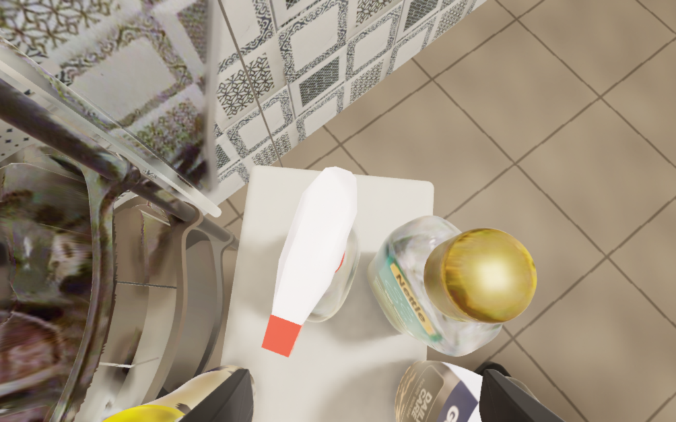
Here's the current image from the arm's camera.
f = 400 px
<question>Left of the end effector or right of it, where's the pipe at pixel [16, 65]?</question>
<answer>left</answer>
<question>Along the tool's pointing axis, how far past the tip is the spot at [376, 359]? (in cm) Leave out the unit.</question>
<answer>21.6</answer>
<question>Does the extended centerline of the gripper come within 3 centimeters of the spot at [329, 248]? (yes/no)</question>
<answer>Yes.</answer>
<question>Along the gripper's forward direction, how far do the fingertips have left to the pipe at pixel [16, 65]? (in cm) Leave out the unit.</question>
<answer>27.6</answer>
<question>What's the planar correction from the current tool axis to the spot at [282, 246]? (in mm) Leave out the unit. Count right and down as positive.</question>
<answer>(-70, +93)</answer>
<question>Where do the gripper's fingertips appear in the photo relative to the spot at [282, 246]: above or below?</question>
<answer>Below.</answer>
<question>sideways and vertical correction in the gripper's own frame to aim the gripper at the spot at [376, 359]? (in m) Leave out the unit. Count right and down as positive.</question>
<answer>(+0.023, +0.182)</answer>
